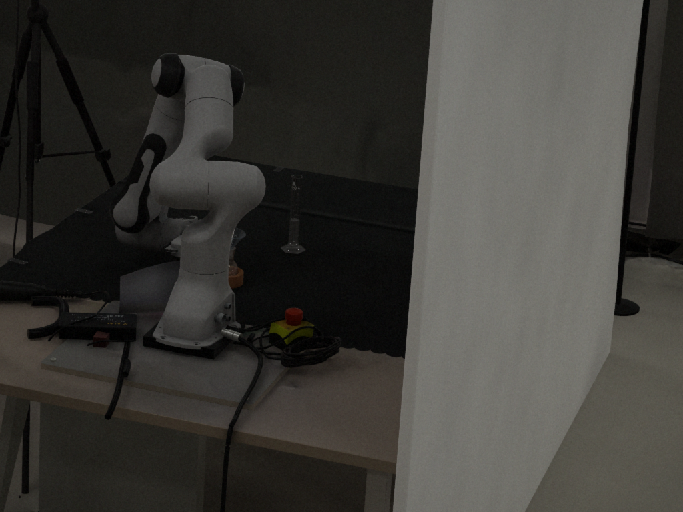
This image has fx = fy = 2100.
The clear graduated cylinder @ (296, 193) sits 5.3 m from the camera.
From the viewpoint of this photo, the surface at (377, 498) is 4.4 m away.
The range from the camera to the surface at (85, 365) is 4.6 m.
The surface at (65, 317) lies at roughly 4.8 m from the camera.
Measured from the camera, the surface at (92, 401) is 4.5 m away.
